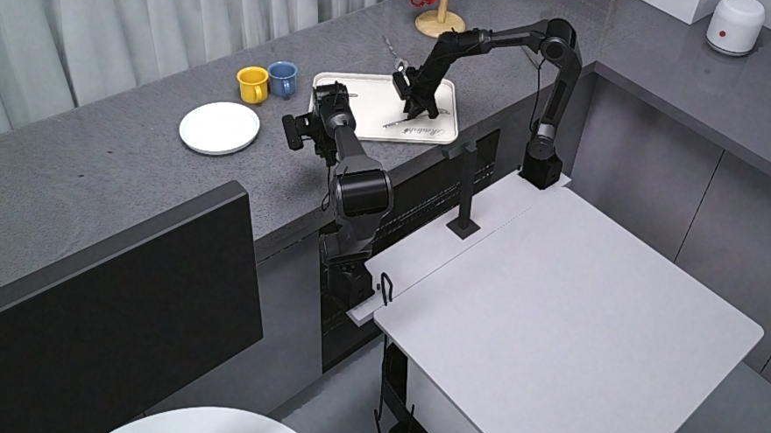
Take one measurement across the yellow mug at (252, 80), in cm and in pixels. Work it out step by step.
Physical span ~ 9.2 cm
Opposite edges: (252, 67), (252, 103)
Span in pixels = 103 - 67 = 36 px
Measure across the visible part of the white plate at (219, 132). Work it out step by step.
Physical span ~ 17.9 cm
Opposite edges: (179, 128), (258, 128)
Span in pixels = 258 - 179 = 79 px
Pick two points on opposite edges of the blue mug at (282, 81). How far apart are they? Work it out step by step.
Physical span ~ 9.4 cm
Opposite edges: (282, 61), (282, 97)
Span in pixels = 97 - 61 = 36 px
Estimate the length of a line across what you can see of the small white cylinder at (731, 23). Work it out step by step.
Physical span ~ 14.3 cm
Opposite edges: (713, 16), (758, 34)
Span in pixels = sqrt((758 - 713)**2 + (34 - 16)**2) = 48 px
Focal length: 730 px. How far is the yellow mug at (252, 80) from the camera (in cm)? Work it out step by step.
Depth = focal length * physical span / span in pixels = 730 * 9.2 / 36 = 186.6 cm
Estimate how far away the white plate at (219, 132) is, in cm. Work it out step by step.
Depth = focal length * physical span / span in pixels = 730 * 17.9 / 79 = 165.4 cm
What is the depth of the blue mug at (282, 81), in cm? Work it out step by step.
Depth = focal length * physical span / span in pixels = 730 * 9.4 / 36 = 190.6 cm
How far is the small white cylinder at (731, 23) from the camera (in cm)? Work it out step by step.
Depth = focal length * physical span / span in pixels = 730 * 14.3 / 48 = 217.5 cm
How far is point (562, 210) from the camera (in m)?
1.76
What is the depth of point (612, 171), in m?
2.44
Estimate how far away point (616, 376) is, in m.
1.42
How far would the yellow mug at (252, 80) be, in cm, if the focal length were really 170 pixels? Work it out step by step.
Depth = focal length * physical span / span in pixels = 170 * 9.2 / 36 = 43.4 cm
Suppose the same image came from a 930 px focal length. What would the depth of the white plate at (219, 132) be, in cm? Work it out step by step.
Depth = focal length * physical span / span in pixels = 930 * 17.9 / 79 = 210.7 cm
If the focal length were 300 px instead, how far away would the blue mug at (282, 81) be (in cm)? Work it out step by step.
Depth = focal length * physical span / span in pixels = 300 * 9.4 / 36 = 78.3 cm
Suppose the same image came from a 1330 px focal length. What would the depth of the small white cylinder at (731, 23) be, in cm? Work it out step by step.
Depth = focal length * physical span / span in pixels = 1330 * 14.3 / 48 = 396.2 cm
